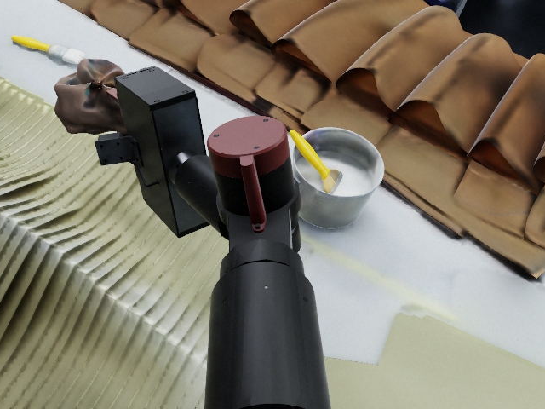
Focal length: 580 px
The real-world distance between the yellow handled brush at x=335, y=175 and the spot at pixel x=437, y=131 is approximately 26.4 centimeters.
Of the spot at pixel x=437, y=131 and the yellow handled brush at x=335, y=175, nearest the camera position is the yellow handled brush at x=335, y=175.
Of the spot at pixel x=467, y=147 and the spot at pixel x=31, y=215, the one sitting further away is the spot at pixel x=467, y=147.
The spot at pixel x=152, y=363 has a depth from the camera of 72.1 centimeters.
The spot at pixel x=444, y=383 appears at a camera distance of 77.3 centimeters.
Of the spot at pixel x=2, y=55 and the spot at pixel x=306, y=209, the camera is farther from the spot at pixel x=2, y=55.
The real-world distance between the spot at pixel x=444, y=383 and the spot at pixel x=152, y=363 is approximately 38.0 centimeters.
